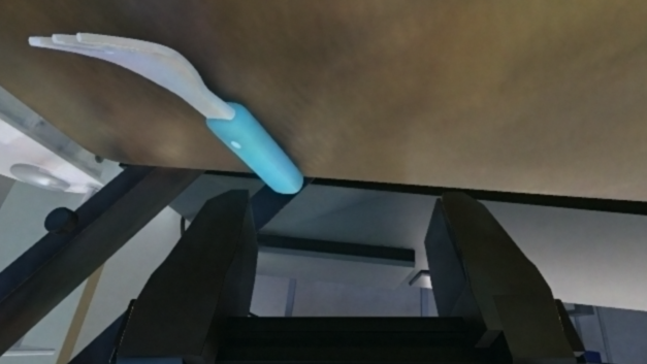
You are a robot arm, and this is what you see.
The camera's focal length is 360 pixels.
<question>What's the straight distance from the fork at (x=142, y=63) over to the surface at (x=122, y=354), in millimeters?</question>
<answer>64 millimeters.</answer>
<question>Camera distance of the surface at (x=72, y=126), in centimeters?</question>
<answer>14 centimeters.</answer>
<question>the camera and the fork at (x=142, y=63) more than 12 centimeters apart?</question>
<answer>No.</answer>
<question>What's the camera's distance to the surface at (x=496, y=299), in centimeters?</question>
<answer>8 centimeters.</answer>
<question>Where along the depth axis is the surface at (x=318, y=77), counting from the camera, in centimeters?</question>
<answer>10 centimeters.</answer>
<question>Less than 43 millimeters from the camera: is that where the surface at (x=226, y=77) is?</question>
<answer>No.</answer>
